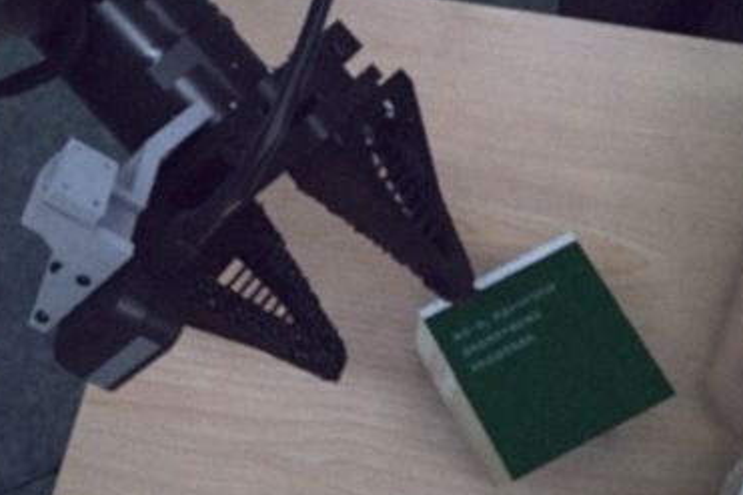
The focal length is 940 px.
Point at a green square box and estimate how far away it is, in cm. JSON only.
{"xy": [551, 361], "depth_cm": 37.6}
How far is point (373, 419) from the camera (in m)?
0.456
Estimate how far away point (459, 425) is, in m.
0.446
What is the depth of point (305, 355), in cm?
35.0
